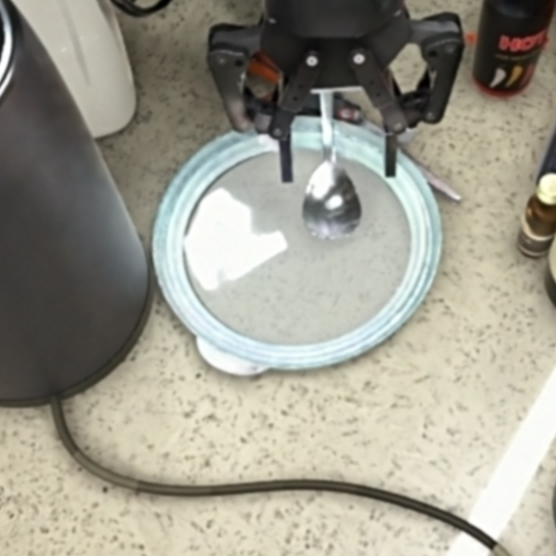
From where this photo was taken, how far away is the silver spoon at pixel (322, 223)? About 24.6 inches.
depth of the point at (478, 503) About 21.2 inches.
Which is closer: the point at (484, 188), the point at (72, 367)? The point at (72, 367).
What's the range from the camera to the point at (18, 447)? About 22.6 inches.
Of the point at (58, 187) and the point at (127, 535), is the latter farther from the camera? True or false? True.
